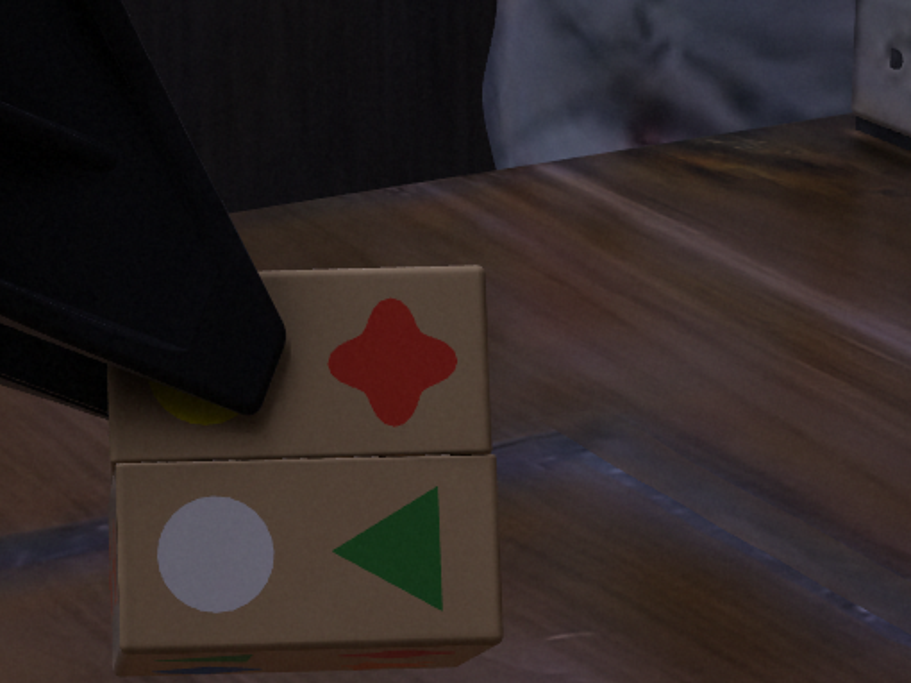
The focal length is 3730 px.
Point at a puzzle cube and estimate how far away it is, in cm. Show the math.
Pixel: (347, 462)
Endpoints: (296, 270), (308, 671)
Apparent size = √((308 - 296)² + (671 - 270)²) = 401 px
Actual size ≈ 5.6 cm
Depth = focal length · actual size / apparent size = 3730 · 5.6 / 401 = 52.1 cm
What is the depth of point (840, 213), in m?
1.020
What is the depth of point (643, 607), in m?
0.760
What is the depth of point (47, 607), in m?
0.773
